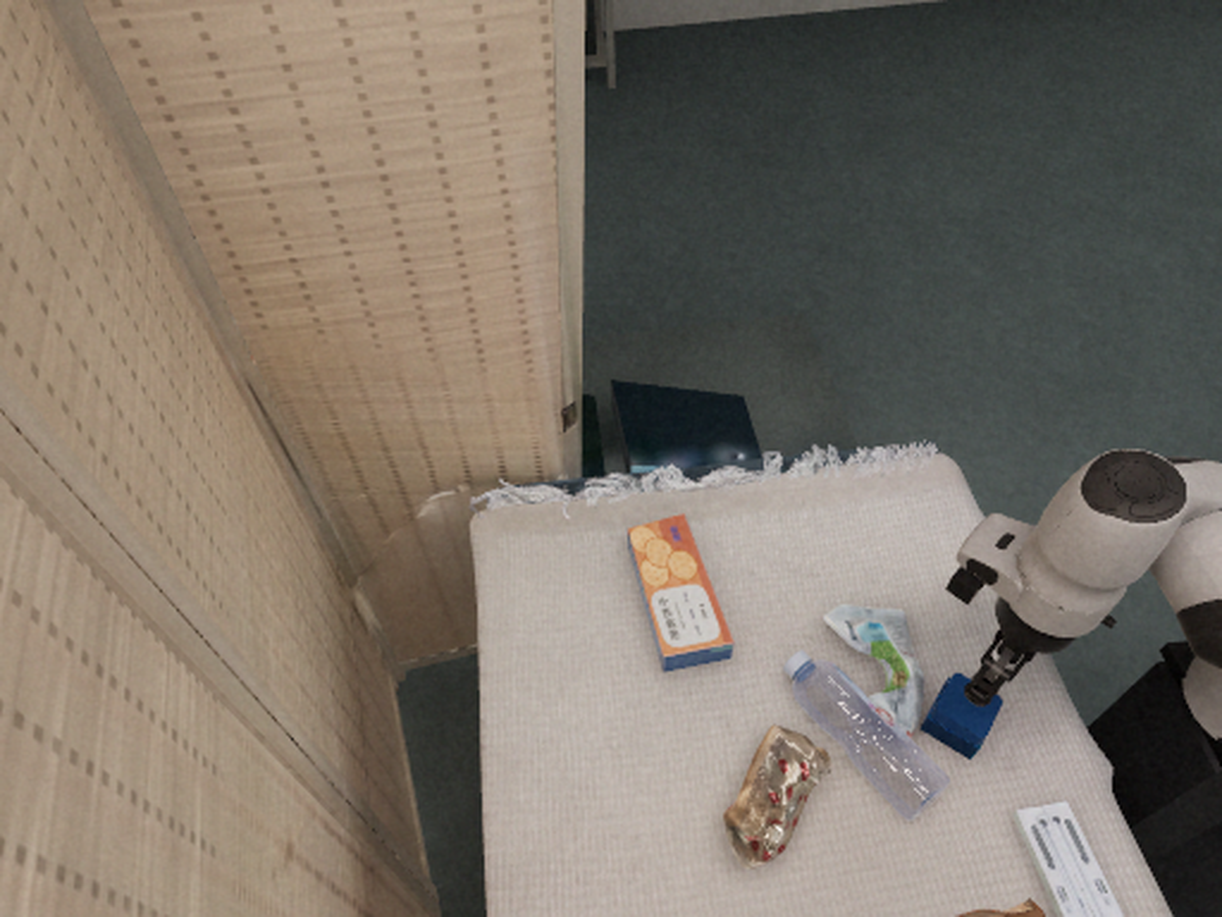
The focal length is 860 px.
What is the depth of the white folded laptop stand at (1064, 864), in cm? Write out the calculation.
True size ≈ 6.6 cm
Edges: (1040, 876), (1092, 851)
Size in pixels = √((1092 - 1040)² + (876 - 851)²) = 58 px
Distance = focal length · true size / size in pixels = 860 · 6.6 / 58 = 97.9 cm
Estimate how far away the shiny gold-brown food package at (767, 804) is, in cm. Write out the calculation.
True size ≈ 15.5 cm
Edges: (737, 857), (806, 737)
Size in pixels = √((806 - 737)² + (857 - 737)²) = 138 px
Distance = focal length · true size / size in pixels = 860 · 15.5 / 138 = 96.6 cm
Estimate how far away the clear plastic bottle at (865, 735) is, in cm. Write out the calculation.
True size ≈ 5.8 cm
Edges: (847, 754), (882, 719)
Size in pixels = √((882 - 847)² + (754 - 719)²) = 49 px
Distance = focal length · true size / size in pixels = 860 · 5.8 / 49 = 101.8 cm
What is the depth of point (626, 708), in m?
1.066
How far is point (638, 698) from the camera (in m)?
1.073
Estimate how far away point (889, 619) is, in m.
1.112
